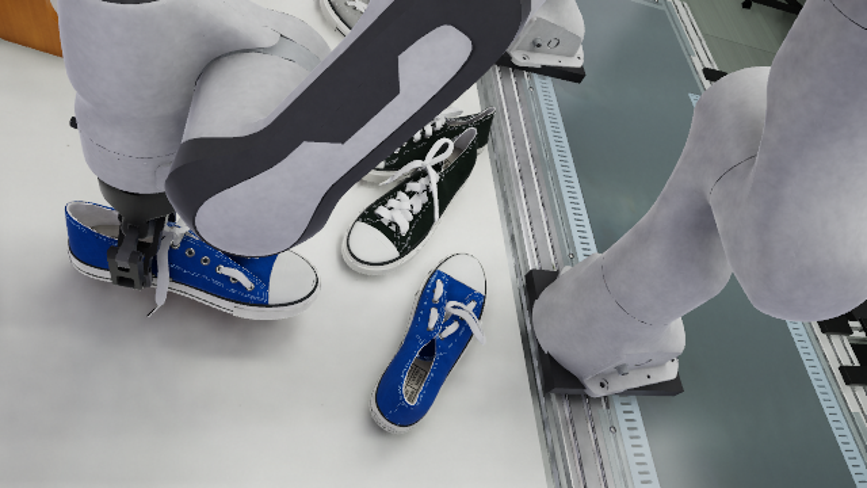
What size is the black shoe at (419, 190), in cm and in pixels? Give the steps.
Actual span ~ 24.2 cm
Edge pixels: (359, 272), (464, 130)
Apparent span = sqrt((464 - 359)**2 + (272 - 130)**2) = 177 px
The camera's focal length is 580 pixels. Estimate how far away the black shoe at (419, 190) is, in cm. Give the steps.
Depth = focal length * actual span / apparent span = 580 * 24.2 / 177 = 79.3 cm
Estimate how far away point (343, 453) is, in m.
0.625
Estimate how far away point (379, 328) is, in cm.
71.5
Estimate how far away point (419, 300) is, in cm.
72.5
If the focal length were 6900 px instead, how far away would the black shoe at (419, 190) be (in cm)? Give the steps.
Depth = focal length * actual span / apparent span = 6900 * 24.2 / 177 = 943.4 cm
